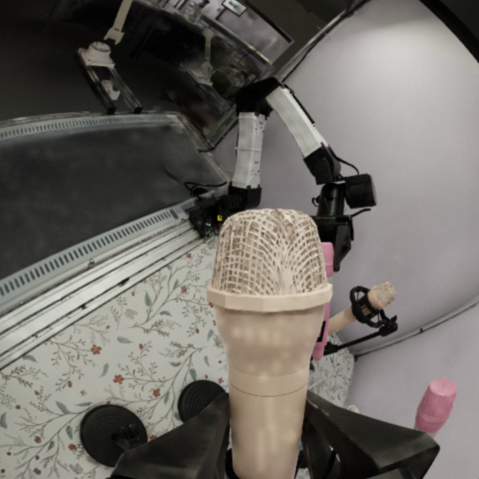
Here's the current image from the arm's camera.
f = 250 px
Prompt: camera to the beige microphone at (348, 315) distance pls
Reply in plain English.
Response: It's 18.0 inches away.

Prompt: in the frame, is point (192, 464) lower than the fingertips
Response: Yes.

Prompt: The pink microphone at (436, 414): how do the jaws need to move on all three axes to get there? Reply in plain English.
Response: The move is 7.9 inches to the right, 4.6 inches down and 2.2 inches forward.

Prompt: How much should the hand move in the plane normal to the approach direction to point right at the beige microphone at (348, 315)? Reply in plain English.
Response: To center the beige microphone at (348, 315) on the tool axis, the gripper moves 8.0 inches to the right and 3.5 inches down.

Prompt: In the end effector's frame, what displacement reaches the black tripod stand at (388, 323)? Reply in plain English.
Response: Measured from the fingertips in the gripper's own frame, the black tripod stand at (388, 323) lies 11.2 inches to the right, 4.2 inches down and 12.6 inches forward.

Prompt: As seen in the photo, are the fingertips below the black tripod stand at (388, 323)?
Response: Yes.

